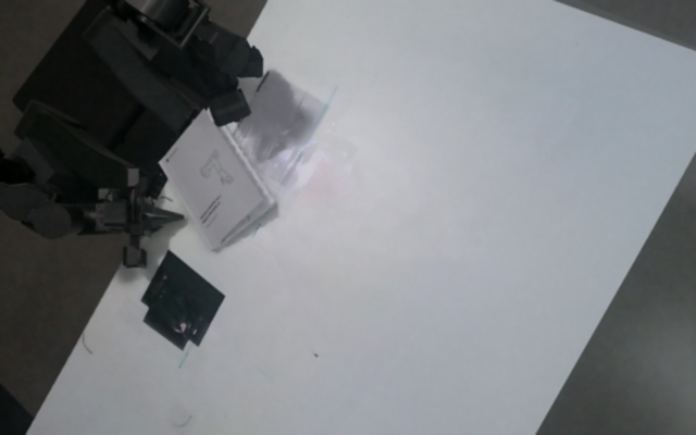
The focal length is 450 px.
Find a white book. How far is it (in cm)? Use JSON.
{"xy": [224, 203], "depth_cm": 81.2}
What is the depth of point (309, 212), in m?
0.809
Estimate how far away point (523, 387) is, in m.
0.688
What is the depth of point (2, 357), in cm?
184.3
